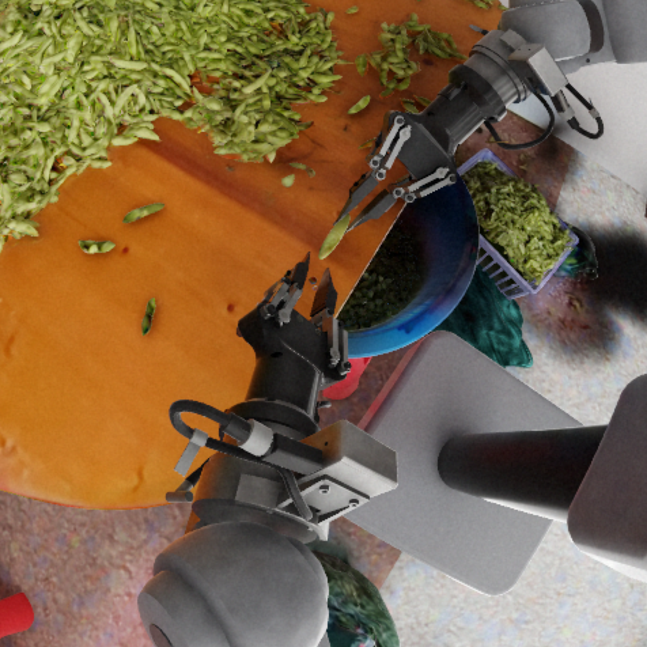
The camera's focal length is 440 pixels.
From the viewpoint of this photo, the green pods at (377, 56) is 20.9 inches away.
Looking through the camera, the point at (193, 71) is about 20.1 inches away.
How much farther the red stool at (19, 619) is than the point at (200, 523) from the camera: 24.6 inches.
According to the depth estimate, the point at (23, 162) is 17.2 inches from the camera.
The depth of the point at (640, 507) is 10.0 inches.
